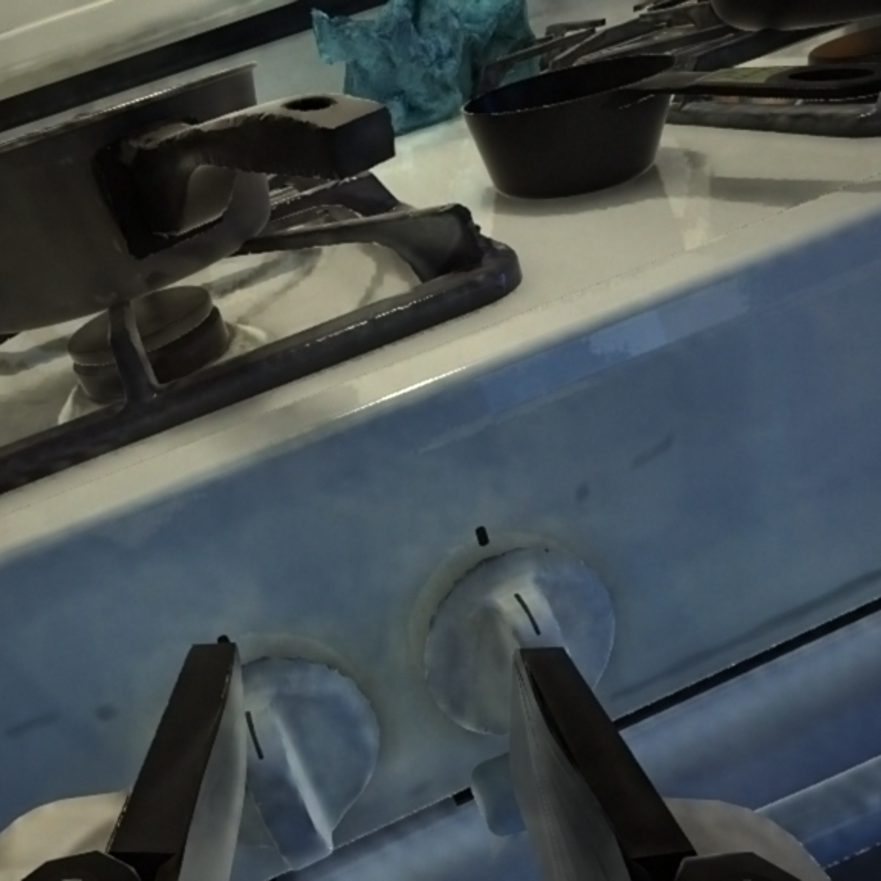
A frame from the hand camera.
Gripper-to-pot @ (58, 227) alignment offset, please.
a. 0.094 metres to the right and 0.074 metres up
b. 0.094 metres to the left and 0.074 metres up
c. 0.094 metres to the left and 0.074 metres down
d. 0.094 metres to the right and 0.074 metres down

b

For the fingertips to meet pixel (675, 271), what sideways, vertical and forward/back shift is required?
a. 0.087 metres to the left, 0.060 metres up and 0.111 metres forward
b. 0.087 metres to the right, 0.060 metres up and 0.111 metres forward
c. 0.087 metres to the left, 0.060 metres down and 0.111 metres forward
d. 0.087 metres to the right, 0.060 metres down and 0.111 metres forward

b

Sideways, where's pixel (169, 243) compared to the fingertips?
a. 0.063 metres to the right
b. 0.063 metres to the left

b

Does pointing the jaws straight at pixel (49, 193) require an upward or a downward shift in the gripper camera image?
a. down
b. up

b

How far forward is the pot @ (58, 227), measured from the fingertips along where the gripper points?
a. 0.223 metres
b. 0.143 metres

b

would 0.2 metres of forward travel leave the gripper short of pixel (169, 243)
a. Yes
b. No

b

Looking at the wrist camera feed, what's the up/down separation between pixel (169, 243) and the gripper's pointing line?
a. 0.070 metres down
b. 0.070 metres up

b

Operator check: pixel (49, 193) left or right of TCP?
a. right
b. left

b

